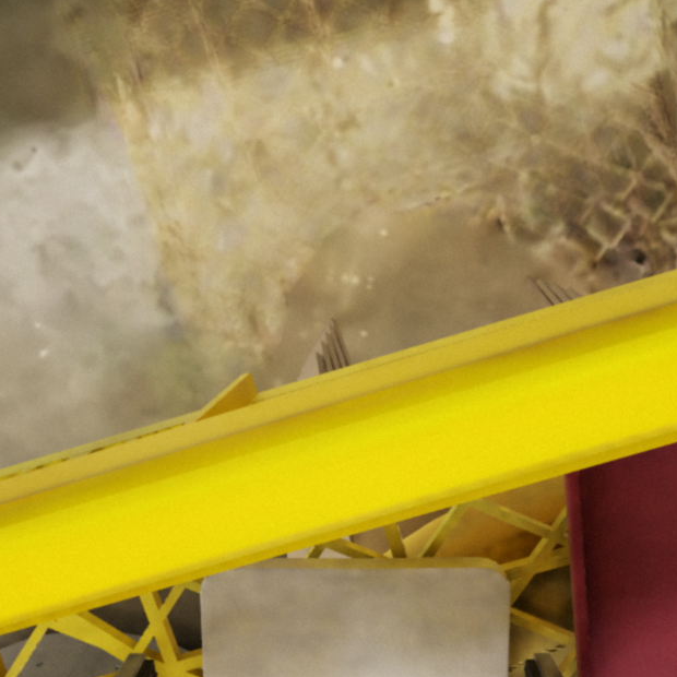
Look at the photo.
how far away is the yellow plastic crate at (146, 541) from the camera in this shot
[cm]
~7.5 cm.
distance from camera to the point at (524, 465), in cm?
~7.2 cm.
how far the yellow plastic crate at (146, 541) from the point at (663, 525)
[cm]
~14.4 cm.
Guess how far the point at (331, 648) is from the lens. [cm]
~18.3 cm.
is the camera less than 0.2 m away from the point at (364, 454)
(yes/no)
Yes.
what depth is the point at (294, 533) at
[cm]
~7.4 cm.
